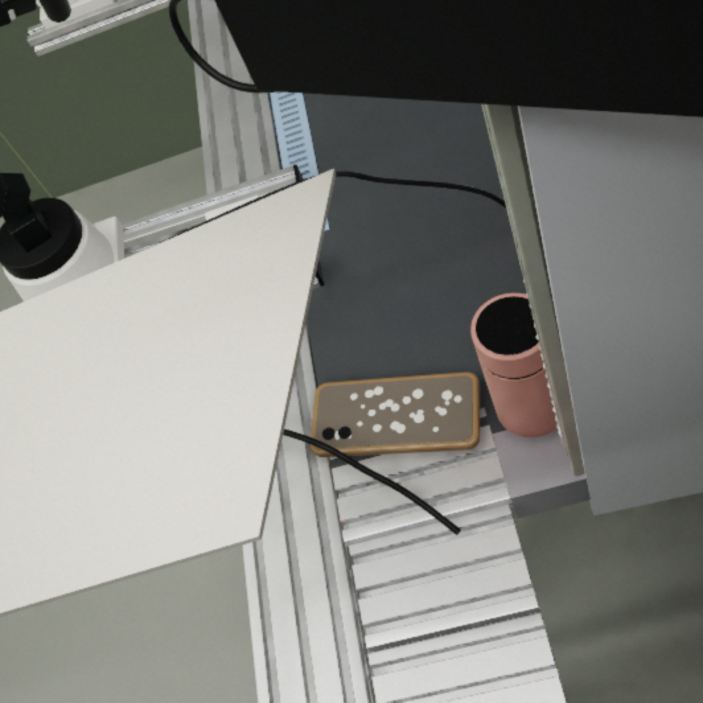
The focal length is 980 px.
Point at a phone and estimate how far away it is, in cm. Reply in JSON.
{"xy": [418, 424], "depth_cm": 85.6}
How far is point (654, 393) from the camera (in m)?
0.680
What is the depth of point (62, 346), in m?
0.527
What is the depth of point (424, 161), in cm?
103.6
